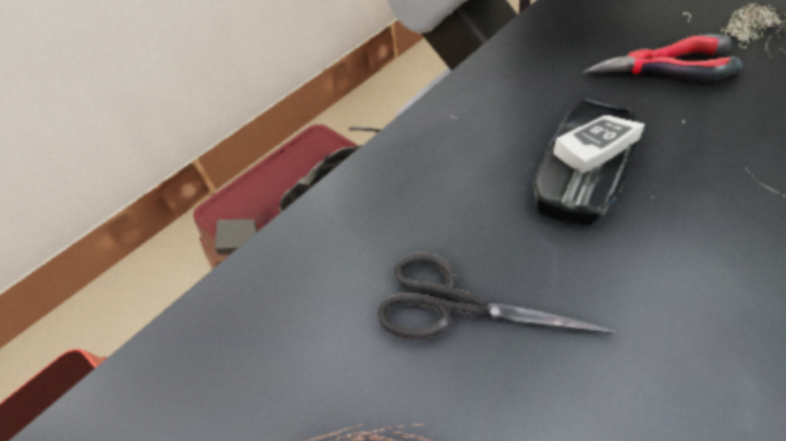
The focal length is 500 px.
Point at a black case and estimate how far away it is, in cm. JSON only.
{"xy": [596, 195], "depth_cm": 34.4}
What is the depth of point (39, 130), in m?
1.060
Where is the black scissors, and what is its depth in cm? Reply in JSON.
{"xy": [474, 304], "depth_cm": 32.2}
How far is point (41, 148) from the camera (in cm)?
108.1
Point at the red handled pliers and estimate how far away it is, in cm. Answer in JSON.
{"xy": [662, 66], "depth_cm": 43.1}
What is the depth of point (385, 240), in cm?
36.3
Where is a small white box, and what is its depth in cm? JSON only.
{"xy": [584, 141], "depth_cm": 35.3}
